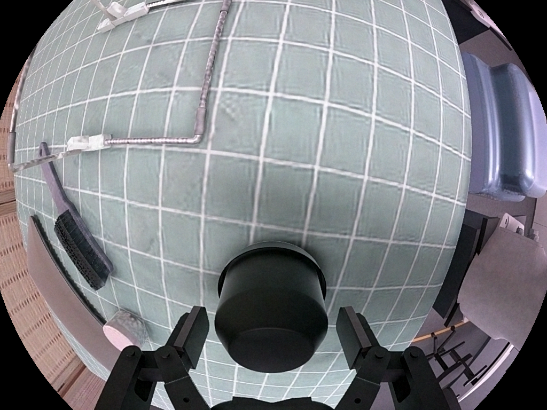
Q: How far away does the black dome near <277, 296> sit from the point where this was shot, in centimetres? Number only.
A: 9.1
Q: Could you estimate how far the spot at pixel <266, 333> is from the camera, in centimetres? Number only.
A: 8.1
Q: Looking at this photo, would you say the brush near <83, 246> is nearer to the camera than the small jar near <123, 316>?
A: Yes.
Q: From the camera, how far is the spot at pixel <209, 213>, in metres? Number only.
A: 0.141
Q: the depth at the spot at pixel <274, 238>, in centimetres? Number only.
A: 14.5
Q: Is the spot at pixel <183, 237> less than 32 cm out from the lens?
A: Yes.
